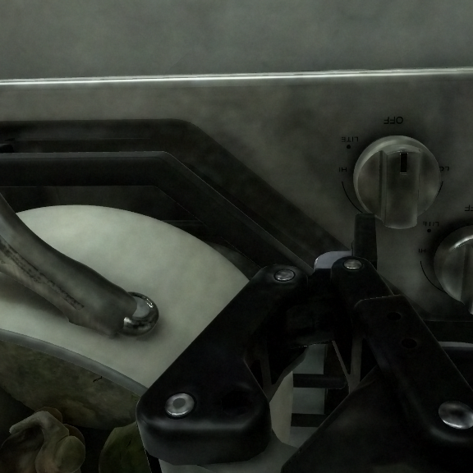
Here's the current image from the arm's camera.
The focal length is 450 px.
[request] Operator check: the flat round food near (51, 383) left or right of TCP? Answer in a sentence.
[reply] Pretty sure it's left.
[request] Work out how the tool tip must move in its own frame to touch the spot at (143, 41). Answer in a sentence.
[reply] The TCP reaches the spot at (143, 41) after a tool-frame translation of 139 millimetres to the left, 60 millimetres up and 98 millimetres forward.
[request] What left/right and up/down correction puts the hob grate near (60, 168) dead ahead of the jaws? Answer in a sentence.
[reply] Adjust 172 millimetres to the left and 4 millimetres up.
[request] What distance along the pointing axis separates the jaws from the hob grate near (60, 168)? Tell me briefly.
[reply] Roughly 50 millimetres.
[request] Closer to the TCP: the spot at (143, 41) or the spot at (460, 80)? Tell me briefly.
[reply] the spot at (460, 80)
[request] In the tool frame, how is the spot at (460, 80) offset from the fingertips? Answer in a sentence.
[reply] The TCP reaches the spot at (460, 80) after a tool-frame translation of 28 millimetres to the right, 42 millimetres up and 92 millimetres forward.
